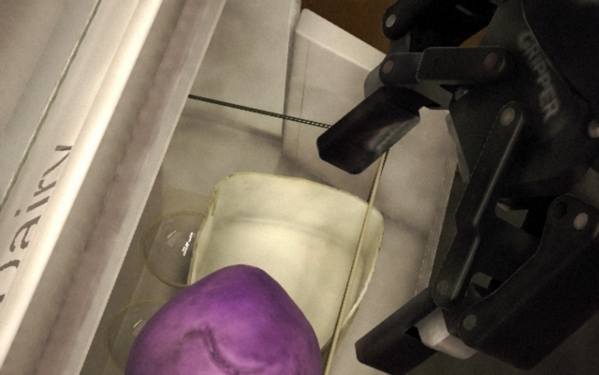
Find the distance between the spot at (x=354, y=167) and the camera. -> 0.586 metres
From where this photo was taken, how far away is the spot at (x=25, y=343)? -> 0.292 metres
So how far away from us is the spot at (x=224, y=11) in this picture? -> 0.707 metres
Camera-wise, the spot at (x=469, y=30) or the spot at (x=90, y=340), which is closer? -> The spot at (x=90, y=340)
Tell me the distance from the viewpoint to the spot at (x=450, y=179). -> 0.651 metres
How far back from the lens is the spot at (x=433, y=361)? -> 2.143 metres
